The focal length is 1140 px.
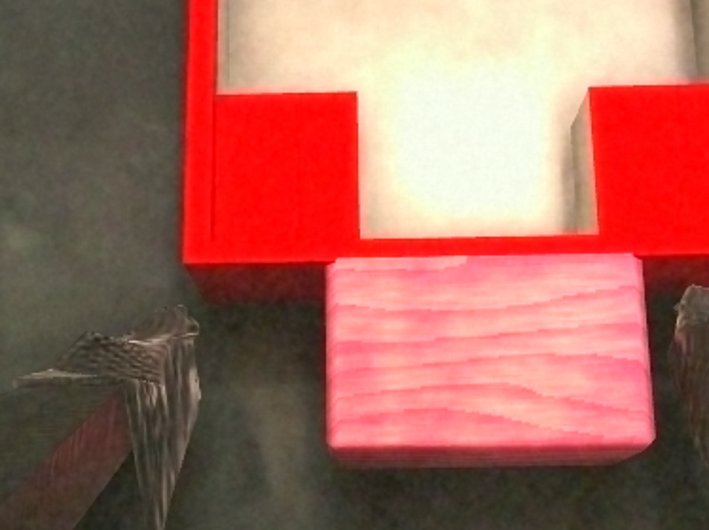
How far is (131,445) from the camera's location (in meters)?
0.124

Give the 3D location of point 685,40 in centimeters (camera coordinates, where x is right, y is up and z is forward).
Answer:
(4.9, 3.3, 17.1)

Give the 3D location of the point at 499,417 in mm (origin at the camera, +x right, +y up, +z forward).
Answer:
(18, -19, 138)

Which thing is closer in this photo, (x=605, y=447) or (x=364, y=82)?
(x=605, y=447)

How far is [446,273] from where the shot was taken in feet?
0.468

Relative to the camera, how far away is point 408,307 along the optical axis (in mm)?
142

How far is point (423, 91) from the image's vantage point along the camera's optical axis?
0.169 meters

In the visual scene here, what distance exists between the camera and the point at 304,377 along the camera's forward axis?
161 millimetres

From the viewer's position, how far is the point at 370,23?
0.172 metres

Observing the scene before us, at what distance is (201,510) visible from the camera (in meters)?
0.156

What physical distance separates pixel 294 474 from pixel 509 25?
0.074 meters

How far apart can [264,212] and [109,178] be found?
0.033 m

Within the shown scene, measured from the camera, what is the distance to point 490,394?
0.454 feet

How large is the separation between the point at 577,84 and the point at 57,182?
0.257ft

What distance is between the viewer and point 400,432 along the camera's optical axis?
0.450 feet

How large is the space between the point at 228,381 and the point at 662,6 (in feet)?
0.280

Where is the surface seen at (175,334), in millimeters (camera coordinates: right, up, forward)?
(-22, -9, 142)

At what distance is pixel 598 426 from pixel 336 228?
1.64 inches

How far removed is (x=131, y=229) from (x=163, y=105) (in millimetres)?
20

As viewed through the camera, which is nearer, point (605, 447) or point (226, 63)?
point (605, 447)
